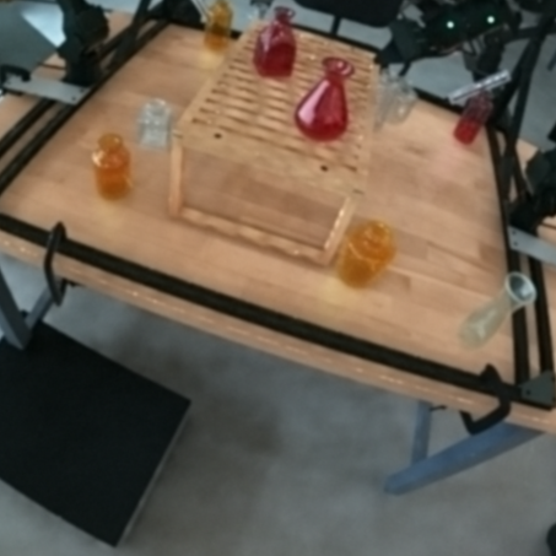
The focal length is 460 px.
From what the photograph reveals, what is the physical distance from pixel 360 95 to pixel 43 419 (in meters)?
0.995

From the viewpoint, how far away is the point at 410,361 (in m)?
0.603

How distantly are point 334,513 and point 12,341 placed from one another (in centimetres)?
97.9

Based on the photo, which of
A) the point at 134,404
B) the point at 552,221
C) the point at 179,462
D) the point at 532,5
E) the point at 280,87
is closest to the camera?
the point at 532,5

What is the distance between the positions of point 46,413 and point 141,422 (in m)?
0.241

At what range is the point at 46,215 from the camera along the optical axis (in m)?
0.629

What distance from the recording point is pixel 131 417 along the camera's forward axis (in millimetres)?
1055

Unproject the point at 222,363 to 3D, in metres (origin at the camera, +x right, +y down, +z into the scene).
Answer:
(-0.165, 0.259, 1.366)

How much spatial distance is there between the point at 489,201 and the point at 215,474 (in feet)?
3.152

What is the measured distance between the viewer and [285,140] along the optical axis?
0.570m

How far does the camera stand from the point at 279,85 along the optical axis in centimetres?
64.6

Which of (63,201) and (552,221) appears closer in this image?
(63,201)

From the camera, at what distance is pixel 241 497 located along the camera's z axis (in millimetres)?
1151

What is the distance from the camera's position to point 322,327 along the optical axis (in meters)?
0.601

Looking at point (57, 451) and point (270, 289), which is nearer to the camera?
point (270, 289)

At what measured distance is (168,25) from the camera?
1026mm

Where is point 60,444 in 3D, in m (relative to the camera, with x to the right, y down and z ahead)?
(-0.511, 0.406, 0.969)
